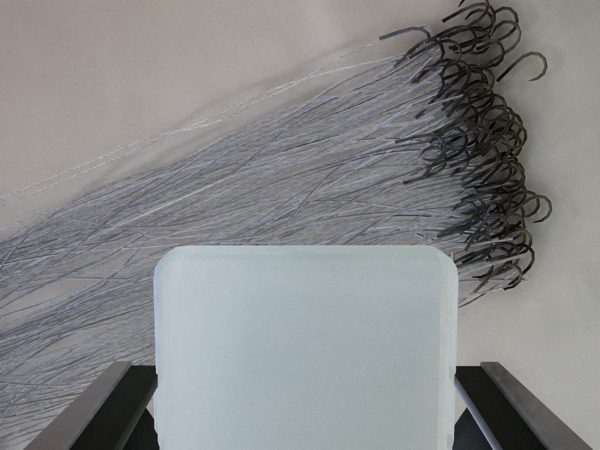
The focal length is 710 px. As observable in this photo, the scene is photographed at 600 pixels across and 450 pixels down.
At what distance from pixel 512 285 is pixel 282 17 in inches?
4.34

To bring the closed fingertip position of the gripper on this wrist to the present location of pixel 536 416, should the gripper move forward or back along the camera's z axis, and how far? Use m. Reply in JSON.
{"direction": "back", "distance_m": 0.042}

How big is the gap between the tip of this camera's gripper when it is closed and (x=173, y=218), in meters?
0.077

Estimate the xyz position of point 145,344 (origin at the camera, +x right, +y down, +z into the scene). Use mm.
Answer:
(-50, 39, 229)

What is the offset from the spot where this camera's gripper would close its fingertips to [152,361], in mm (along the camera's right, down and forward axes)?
(-50, 3, 55)

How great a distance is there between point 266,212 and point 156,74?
55 mm

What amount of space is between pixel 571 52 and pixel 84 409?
174 mm

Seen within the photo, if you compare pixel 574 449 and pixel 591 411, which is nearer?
pixel 574 449

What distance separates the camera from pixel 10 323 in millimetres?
230

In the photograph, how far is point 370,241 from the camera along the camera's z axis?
0.225 metres

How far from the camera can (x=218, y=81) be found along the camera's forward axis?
0.221 metres

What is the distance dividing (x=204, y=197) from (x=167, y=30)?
53 millimetres

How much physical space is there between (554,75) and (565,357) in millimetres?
91

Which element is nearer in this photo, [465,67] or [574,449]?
[574,449]

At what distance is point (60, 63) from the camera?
0.221 m

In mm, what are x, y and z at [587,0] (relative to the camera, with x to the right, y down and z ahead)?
(88, -69, 216)

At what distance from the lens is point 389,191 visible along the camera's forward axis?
0.733 ft

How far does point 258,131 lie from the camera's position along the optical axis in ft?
0.731

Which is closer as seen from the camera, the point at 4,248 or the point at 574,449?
the point at 574,449

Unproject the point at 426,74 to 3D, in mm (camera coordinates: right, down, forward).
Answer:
(39, -47, 220)

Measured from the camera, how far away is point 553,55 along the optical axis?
21.9 cm

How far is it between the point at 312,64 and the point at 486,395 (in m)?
0.117

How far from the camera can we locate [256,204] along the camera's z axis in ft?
0.732

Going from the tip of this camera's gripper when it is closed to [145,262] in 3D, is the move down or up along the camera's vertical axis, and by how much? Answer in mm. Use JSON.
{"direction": "up", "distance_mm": 30}

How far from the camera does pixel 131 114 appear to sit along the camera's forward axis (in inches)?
8.76
